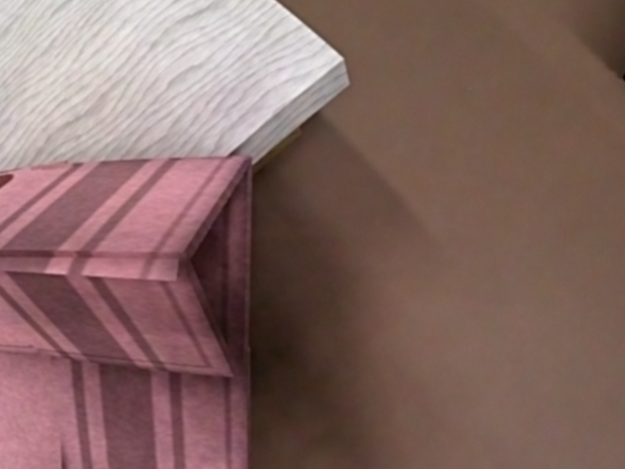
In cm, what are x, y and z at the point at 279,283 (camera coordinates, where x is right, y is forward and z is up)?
(-1.5, 23.9, -2.3)

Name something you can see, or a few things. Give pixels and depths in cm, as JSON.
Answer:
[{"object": "hand towel", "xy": [66, 325], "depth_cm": 14.6}]

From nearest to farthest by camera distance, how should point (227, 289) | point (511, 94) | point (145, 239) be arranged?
point (145, 239), point (227, 289), point (511, 94)

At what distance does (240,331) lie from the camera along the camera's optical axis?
0.556 feet

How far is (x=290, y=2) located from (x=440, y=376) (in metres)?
0.206

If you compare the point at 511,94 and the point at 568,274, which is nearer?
the point at 568,274

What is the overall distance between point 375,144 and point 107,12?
0.444 ft

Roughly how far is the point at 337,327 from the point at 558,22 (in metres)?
0.198

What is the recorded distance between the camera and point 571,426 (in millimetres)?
205

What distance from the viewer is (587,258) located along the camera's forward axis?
0.718 feet

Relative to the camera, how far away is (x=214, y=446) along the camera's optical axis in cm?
17.5

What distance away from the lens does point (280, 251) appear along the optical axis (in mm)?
242

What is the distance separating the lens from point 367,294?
0.760 ft

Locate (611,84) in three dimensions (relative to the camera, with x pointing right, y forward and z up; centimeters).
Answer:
(15.5, 23.2, 8.0)

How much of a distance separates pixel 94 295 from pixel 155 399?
62mm

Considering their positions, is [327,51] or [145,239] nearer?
[145,239]

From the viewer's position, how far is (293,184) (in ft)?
0.810

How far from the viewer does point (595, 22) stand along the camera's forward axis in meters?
0.239
